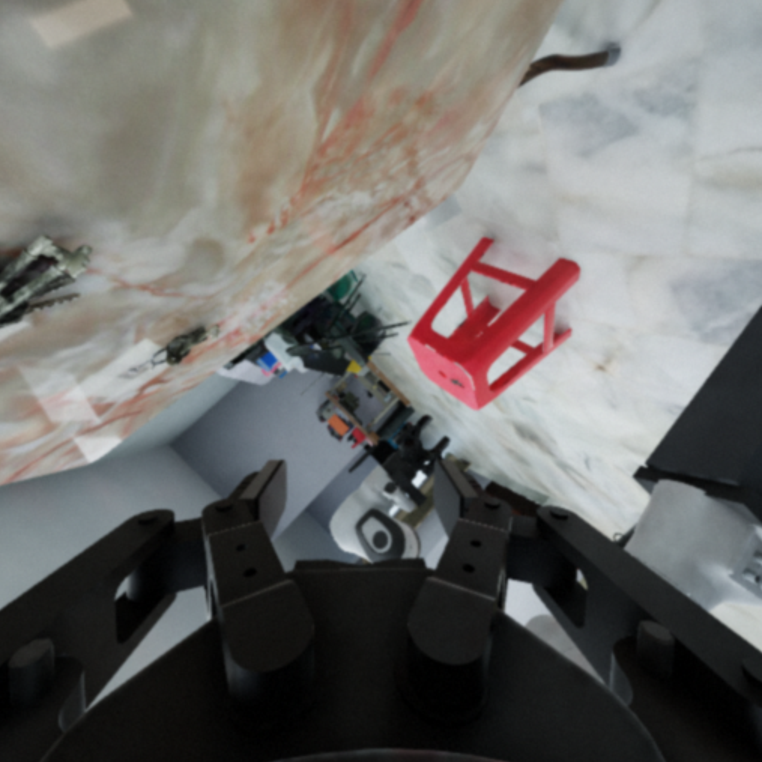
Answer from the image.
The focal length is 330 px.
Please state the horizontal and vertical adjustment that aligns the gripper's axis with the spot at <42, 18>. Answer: 126 mm to the left, 191 mm up
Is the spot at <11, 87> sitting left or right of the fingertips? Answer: left
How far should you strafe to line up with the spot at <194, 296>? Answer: 185 mm to the left
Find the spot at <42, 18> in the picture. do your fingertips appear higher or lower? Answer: lower
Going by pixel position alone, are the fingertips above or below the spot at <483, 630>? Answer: above
